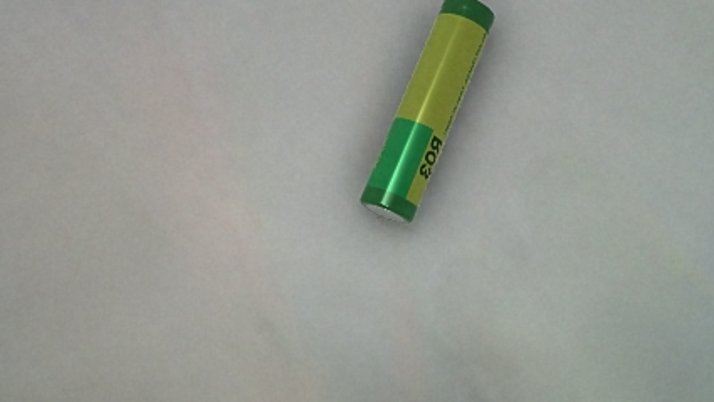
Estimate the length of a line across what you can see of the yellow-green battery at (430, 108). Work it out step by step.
Real span ≈ 1.0 cm
Edge pixels: (403, 97), (455, 118)
Span in the image = √((455 - 403)² + (118 - 97)²) = 56 px
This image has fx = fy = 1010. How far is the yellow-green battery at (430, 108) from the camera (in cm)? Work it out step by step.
Depth = focal length × real span / span in the image = 1010 × 1.0 / 56 = 18.0 cm
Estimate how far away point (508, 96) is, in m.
0.19
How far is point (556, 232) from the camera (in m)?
0.18
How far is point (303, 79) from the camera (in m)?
0.19
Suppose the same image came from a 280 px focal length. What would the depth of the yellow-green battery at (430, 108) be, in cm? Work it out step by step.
Depth = focal length × real span / span in the image = 280 × 1.0 / 56 = 5.0 cm
